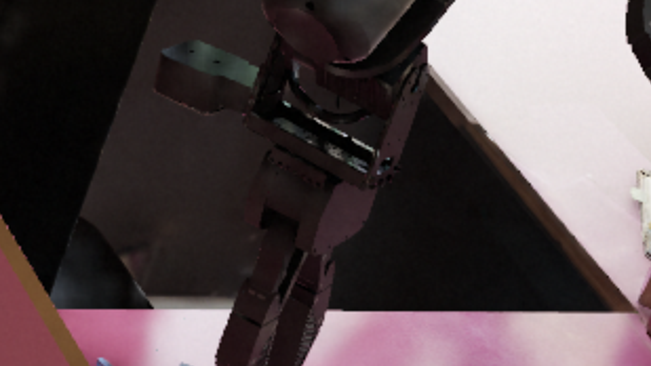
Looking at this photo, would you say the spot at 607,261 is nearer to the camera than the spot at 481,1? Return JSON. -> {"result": true}
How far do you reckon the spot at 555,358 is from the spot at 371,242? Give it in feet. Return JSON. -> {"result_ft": 4.0}
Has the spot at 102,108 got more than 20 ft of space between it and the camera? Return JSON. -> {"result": false}
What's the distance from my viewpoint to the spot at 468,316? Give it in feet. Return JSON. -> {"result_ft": 6.7}
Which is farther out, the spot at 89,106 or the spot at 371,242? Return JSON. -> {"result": "spot at 371,242"}
